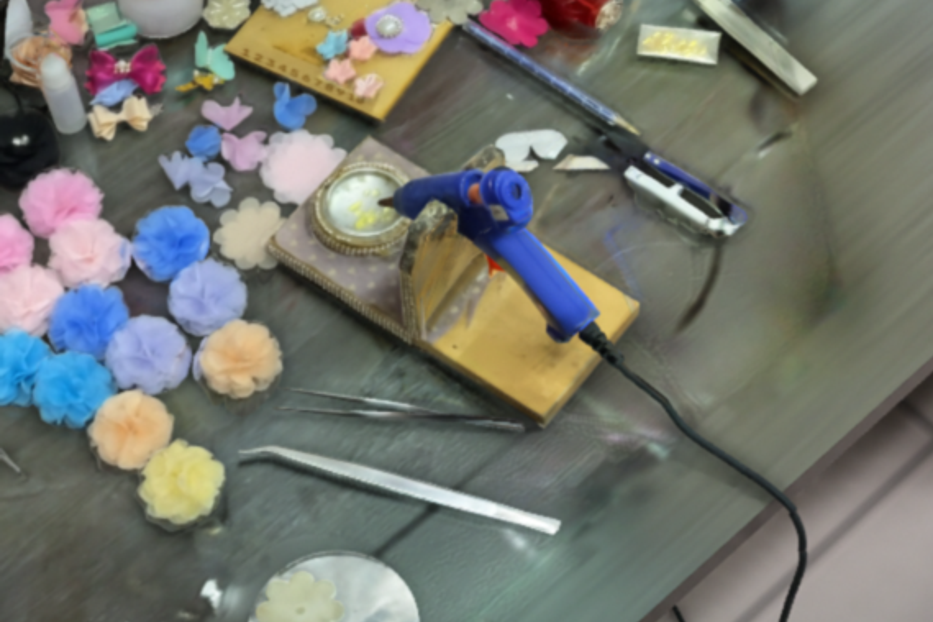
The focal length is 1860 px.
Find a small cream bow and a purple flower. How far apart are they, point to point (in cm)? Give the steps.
Small cream bow: at (136, 118), depth ≈ 122.6 cm
Purple flower: at (394, 20), depth ≈ 126.2 cm
Offset in the image plane ≈ 18.2 cm
Depth offset = 126.2 - 122.6 = 3.6 cm
Distance = √(offset in the image plane² + depth offset²) = √(18.2² + 3.6²) = 18.6 cm
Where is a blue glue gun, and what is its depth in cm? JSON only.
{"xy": [494, 207], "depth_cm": 104.2}
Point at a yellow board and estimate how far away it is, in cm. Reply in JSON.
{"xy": [289, 43], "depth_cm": 126.1}
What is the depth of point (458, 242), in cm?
110.2
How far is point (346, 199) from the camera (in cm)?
117.5
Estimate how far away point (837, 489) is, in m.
1.92
